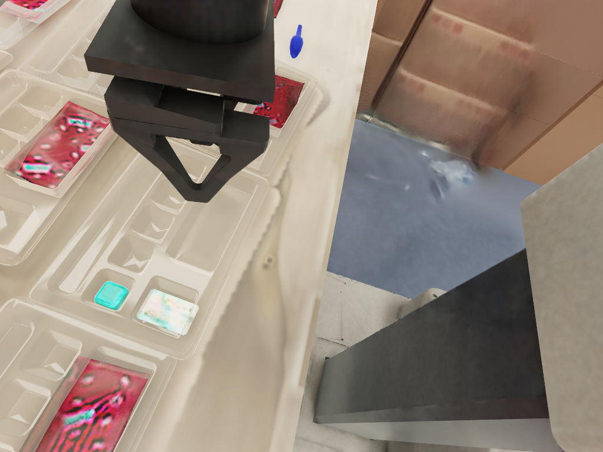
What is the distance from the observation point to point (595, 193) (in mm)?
196

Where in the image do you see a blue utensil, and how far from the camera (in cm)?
(297,45), 39.7 cm

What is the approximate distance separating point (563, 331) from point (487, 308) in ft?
0.301

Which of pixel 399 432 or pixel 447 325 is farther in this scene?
pixel 399 432

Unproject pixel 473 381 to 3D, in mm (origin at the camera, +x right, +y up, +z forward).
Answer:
(134, -120, 266)

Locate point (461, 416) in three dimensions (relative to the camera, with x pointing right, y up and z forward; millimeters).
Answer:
(129, -154, 277)

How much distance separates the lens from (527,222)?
241 mm

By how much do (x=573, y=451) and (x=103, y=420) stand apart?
0.781ft

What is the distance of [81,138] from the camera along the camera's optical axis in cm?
27.0

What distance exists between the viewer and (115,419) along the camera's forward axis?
0.600 ft

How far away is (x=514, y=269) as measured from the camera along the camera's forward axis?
262 millimetres

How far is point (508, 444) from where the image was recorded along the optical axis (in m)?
0.322

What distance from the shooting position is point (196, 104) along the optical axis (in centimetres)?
14.9

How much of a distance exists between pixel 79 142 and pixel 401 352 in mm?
380

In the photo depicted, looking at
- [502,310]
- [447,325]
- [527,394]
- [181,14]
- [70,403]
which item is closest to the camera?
[181,14]

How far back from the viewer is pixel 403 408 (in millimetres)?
353

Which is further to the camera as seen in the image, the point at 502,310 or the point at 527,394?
the point at 502,310

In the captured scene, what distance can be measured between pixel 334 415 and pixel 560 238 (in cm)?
46.1
